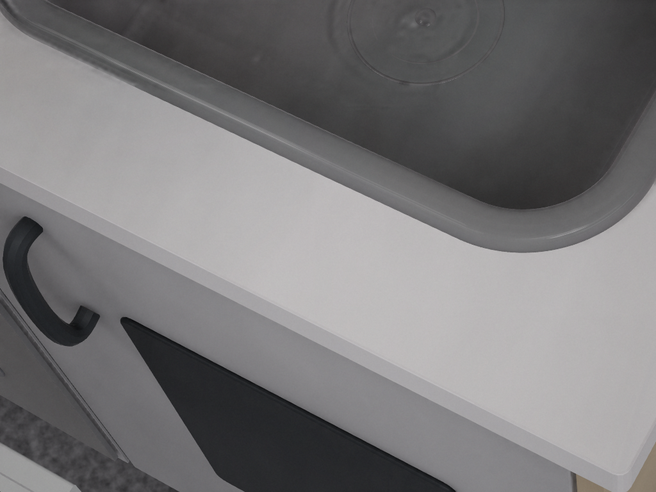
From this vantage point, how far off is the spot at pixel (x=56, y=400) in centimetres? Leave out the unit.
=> 93.9
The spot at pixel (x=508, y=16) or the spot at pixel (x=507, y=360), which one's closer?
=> spot at pixel (x=507, y=360)
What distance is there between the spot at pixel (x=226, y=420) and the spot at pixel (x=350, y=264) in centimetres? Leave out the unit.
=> 21.9
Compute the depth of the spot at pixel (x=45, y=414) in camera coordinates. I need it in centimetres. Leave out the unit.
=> 100.2
